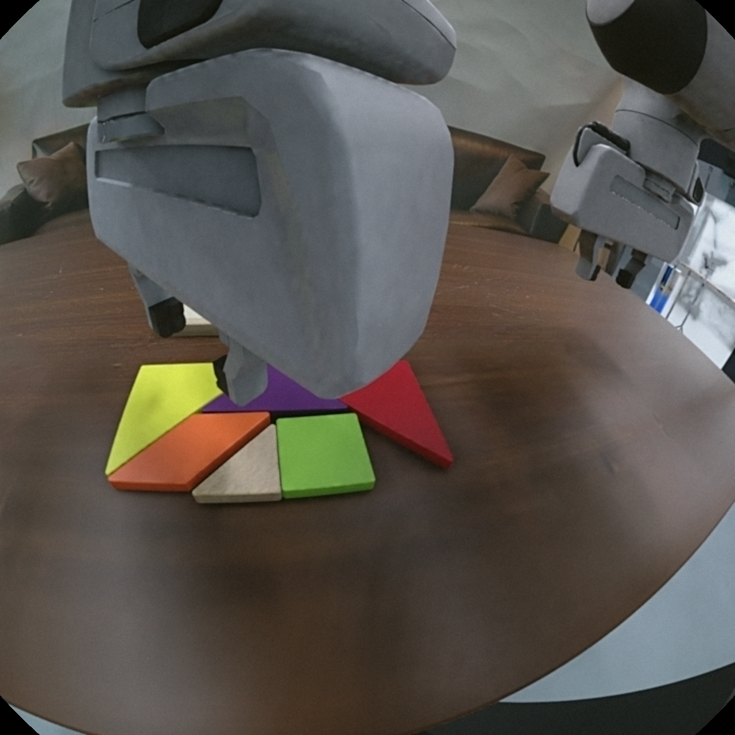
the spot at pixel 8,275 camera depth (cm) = 30.0
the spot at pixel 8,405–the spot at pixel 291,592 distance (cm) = 25.4
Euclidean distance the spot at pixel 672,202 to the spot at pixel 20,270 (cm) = 83.9
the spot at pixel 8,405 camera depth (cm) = 15.4
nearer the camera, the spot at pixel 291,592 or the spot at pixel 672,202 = spot at pixel 291,592
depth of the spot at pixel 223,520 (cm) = 14.5
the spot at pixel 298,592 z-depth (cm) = 12.5
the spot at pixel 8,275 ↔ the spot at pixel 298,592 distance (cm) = 60.8
